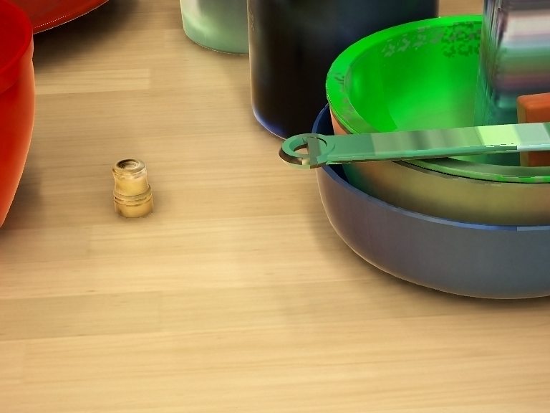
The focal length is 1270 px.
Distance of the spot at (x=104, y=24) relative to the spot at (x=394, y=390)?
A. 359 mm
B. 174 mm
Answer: A.
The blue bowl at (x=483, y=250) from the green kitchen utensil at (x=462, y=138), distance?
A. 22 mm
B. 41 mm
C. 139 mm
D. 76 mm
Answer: B.
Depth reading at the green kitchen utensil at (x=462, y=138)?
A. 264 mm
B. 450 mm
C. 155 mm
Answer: B.
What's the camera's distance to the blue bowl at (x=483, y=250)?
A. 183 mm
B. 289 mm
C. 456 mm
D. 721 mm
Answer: C.
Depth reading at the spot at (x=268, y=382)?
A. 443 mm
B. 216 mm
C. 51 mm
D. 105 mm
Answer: A.
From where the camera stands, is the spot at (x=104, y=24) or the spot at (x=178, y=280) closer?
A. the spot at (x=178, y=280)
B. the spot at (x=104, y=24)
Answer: A.
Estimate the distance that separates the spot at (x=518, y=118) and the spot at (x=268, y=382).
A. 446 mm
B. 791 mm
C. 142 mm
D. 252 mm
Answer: C.
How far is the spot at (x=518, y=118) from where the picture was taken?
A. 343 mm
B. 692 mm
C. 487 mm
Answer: C.
